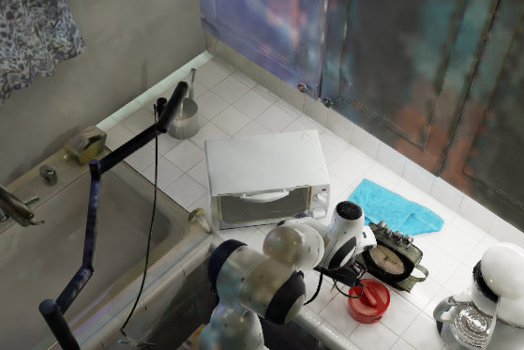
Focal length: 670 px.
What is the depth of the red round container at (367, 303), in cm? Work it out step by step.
Actual span ≈ 13.2 cm
Endpoints: (355, 320), (382, 284)
Apparent span = sqrt((382 - 355)^2 + (320 - 284)^2) = 45 px
Distance from the camera = focal length * actual span / apparent span = 670 * 13.2 / 45 = 196.5 cm
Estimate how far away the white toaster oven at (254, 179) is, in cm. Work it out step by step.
Actual span ≈ 36.0 cm
Endpoints: (207, 185), (327, 172)
Apparent span = sqrt((327 - 207)^2 + (185 - 172)^2) = 121 px
Distance from the camera = focal length * actual span / apparent span = 670 * 36.0 / 121 = 199.3 cm
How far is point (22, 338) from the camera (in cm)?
208.3
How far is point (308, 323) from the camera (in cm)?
193.5
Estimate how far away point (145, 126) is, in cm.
236.2
